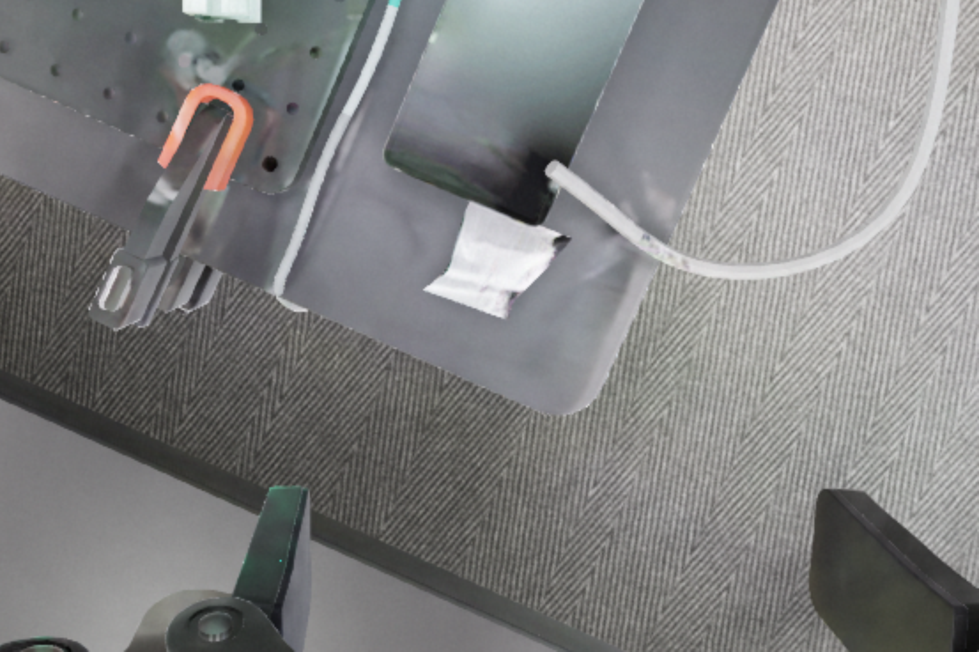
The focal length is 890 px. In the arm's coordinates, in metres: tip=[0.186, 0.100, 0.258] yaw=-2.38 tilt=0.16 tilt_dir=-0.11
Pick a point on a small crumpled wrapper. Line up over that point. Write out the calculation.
Small crumpled wrapper: at (480, 248)
Spot straight below the gripper: (510, 312)
Error right in the picture ≈ -0.013 m
Error up in the picture ≈ 0.029 m
Picture right, in the arm's axes = (cos(yaw), sin(yaw)) = (cos(-2.38), sin(-2.38)) = (-0.724, -0.690)
Picture up, in the arm's axes = (-sin(yaw), cos(yaw)) = (0.690, -0.724)
Move = error right · picture right + error up · picture up = -0.013 · (-0.724, -0.690) + 0.029 · (0.690, -0.724) = (0.029, -0.012) m
New position = tip + move = (0.186, 0.100) + (0.029, -0.012) = (0.215, 0.088) m
Length of the move = √(0.029² + (-0.012)²) = 0.031 m
Lined up to begin with (within 0.02 m)? 0.031 ≥ 0.02, so no
